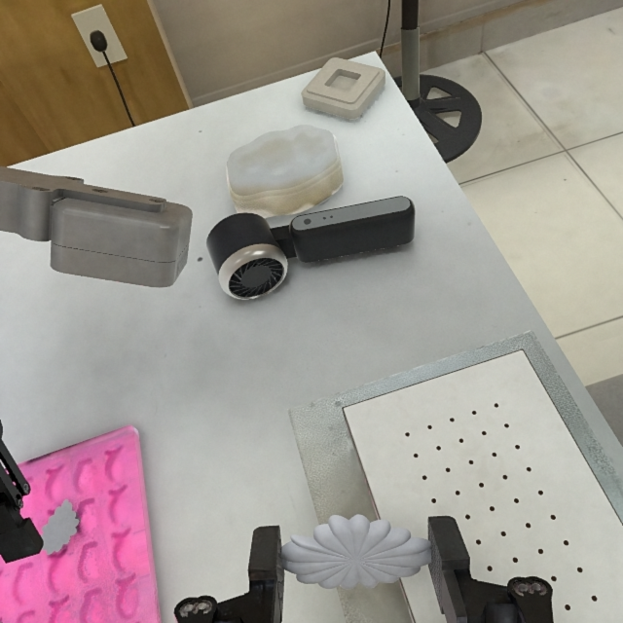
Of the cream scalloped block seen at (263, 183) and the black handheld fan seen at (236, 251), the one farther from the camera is the cream scalloped block.
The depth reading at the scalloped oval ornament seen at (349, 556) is 16.2 centimeters.
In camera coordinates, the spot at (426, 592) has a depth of 21.6 centimeters.
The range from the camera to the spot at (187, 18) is 147.3 centimeters.
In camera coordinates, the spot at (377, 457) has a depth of 24.6 centimeters.
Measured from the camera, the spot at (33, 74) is 129.8 centimeters away.
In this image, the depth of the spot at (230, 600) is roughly 14.6 centimeters.
